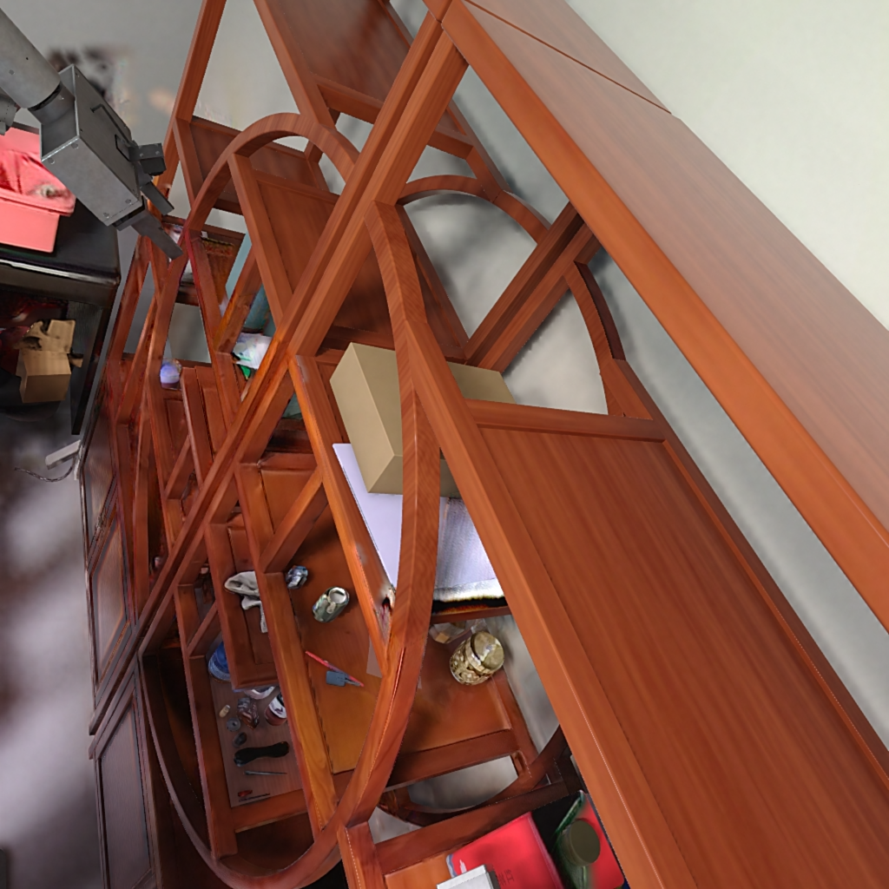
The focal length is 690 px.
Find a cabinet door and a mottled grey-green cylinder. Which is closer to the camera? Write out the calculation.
Cabinet door: at (115, 803), depth ≈ 160.3 cm
Mottled grey-green cylinder: at (338, 602), depth ≈ 97.1 cm
Depths: 97.1 < 160.3
Closer: mottled grey-green cylinder
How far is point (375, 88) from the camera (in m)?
1.108
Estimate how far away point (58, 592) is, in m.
2.092
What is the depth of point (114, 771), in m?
1.627
